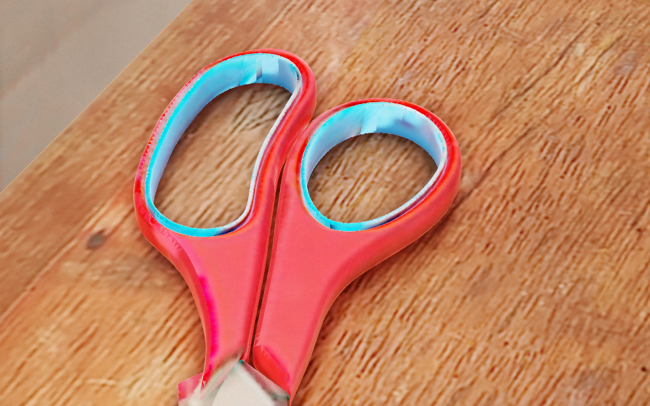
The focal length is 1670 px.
lens-to-surface at column 172, row 145 distance - 0.419m
the surface at column 172, row 145 ↔ the surface at column 411, row 106 distance - 0.061m
sensor-to-surface at column 411, row 106 distance - 0.419m
the surface at column 300, row 134 distance from viewpoint - 0.412m
